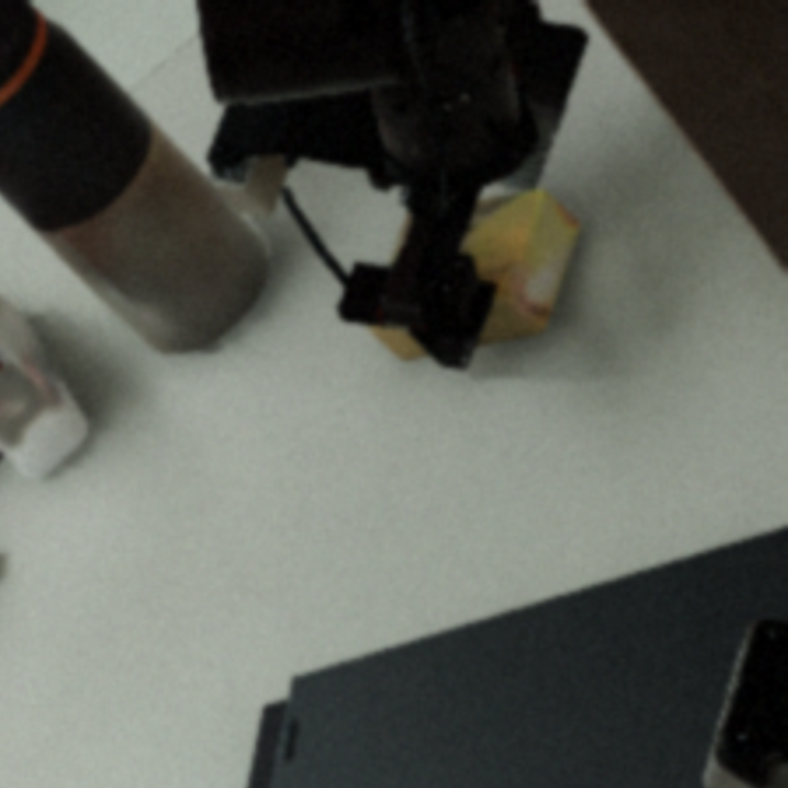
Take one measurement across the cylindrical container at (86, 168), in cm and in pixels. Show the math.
Actual span ≈ 6.9 cm
Edge pixels: (28, 225), (145, 112)
Apparent span = sqrt((145 - 28)^2 + (225 - 112)^2) = 163 px
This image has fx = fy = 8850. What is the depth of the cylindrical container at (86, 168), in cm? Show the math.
Depth = focal length * actual span / apparent span = 8850 * 6.9 / 163 = 374.6 cm
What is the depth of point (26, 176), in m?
3.73
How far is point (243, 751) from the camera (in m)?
3.62
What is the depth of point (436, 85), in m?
3.54
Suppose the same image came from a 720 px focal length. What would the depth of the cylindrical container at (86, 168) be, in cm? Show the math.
Depth = focal length * actual span / apparent span = 720 * 6.9 / 163 = 30.5 cm
